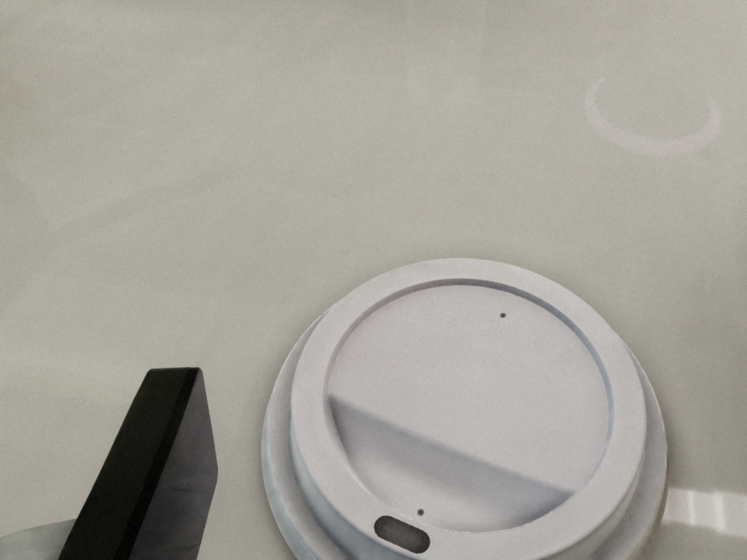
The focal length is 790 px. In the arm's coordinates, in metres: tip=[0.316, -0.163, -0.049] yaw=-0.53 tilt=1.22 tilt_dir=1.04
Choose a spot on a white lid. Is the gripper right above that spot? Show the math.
White lid: at (527, 445)
Where the gripper would land: (481, 488)
Error right in the picture ≈ 0.009 m
Error up in the picture ≈ 0.008 m
Picture right, in the arm's axes = (cos(yaw), sin(yaw)) = (cos(-0.53), sin(-0.53)) = (0.863, -0.506)
Picture up, in the arm's axes = (-sin(yaw), cos(yaw)) = (0.506, 0.863)
Move = error right · picture right + error up · picture up = 0.009 · (0.863, -0.506) + 0.008 · (0.506, 0.863) = (0.012, 0.002) m
Target = tip + move = (0.316, -0.163) + (0.012, 0.002) = (0.328, -0.161) m
Distance to move = √(0.012² + 0.002²) = 0.012 m
Lined up (within 0.02 m)? 0.012 < 0.02, so yes
